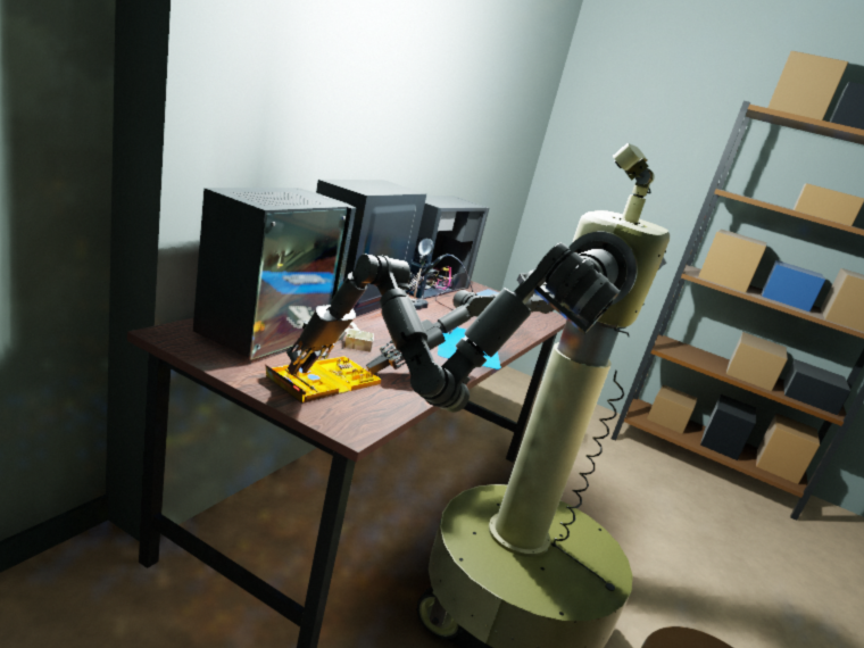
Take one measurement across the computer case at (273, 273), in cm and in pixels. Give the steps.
True size: about 44.8 cm
Edges: (267, 354), (280, 187)
Size in pixels = sqrt((280 - 267)^2 + (354 - 187)^2) = 168 px
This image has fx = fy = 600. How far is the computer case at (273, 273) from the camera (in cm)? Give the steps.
Depth = focal length * true size / size in pixels = 600 * 44.8 / 168 = 160.0 cm
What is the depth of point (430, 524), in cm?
230.1
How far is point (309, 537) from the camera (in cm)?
207.7
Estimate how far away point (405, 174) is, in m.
2.371
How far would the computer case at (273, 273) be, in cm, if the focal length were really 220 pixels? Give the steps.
Depth = focal length * true size / size in pixels = 220 * 44.8 / 168 = 58.7 cm
